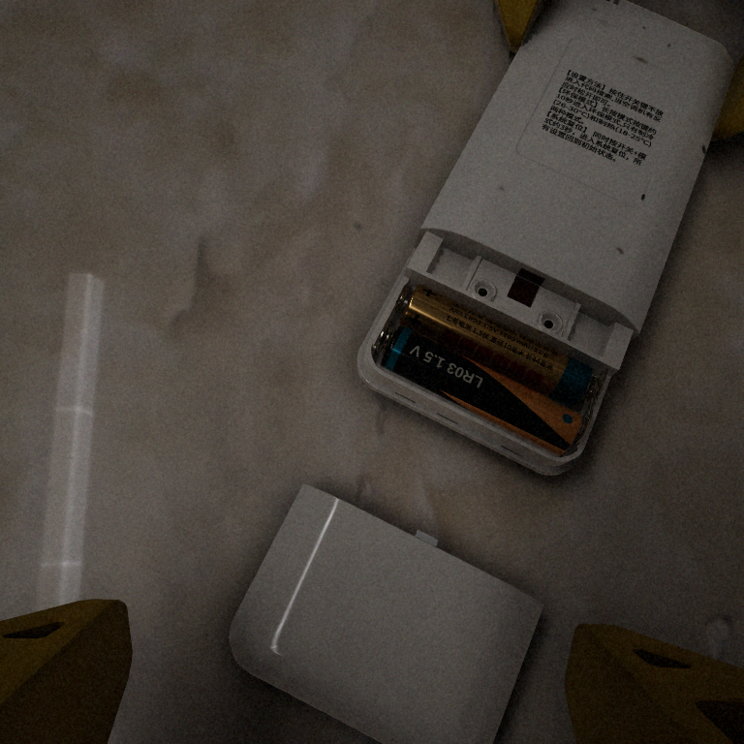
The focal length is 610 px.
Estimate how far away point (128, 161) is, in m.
0.154
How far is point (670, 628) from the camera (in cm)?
13.1
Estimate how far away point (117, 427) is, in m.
0.134
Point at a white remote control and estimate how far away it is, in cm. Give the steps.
Location: (568, 239)
Opposite edges: (452, 169), (661, 274)
Apparent size = sqrt((661 - 452)**2 + (274 - 169)**2) = 234 px
Actual size ~ 5.3 cm
Distance = focal length * actual size / apparent size = 610 * 5.3 / 234 = 13.8 cm
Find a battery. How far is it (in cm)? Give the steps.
Location: (526, 418)
Opposite edges: (387, 343), (575, 437)
Apparent size = sqrt((575 - 387)**2 + (437 - 343)**2) = 210 px
Actual size ~ 4.3 cm
Distance = focal length * actual size / apparent size = 610 * 4.3 / 210 = 12.5 cm
